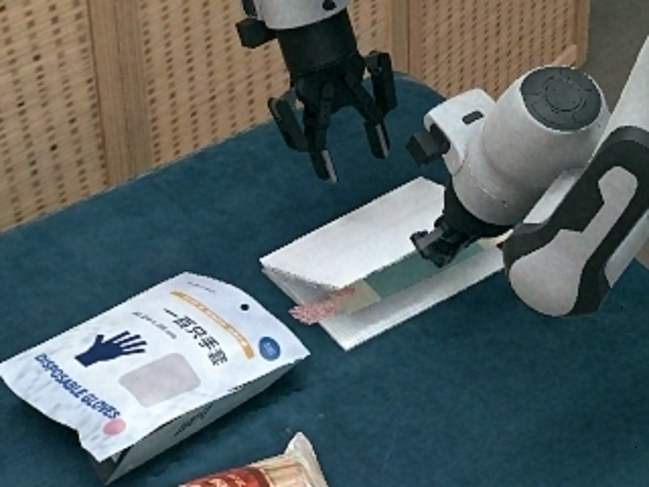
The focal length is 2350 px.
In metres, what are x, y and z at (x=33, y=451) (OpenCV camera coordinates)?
(-0.276, 0.197, 2.221)

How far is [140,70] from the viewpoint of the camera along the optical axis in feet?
9.71

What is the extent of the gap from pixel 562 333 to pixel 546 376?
6.3 cm

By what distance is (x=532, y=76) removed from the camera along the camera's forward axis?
2.05 metres

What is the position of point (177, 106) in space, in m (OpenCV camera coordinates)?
(-0.192, -0.179, 3.058)

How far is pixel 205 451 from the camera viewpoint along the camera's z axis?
2.21 metres

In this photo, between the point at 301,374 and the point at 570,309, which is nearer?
the point at 570,309

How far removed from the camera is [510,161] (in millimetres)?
2075

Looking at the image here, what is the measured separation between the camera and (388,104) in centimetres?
238.5

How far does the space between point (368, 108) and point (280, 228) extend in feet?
0.56

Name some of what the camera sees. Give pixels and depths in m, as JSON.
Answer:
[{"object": "notebook", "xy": [345, 246], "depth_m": 2.375}]

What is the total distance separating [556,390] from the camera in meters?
2.26

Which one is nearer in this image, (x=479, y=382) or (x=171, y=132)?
(x=479, y=382)

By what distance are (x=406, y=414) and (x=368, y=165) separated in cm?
37.7

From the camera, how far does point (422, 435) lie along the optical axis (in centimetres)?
222.4

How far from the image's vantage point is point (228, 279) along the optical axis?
2397 millimetres

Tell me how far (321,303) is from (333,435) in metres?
0.17

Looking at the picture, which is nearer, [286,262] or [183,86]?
[286,262]
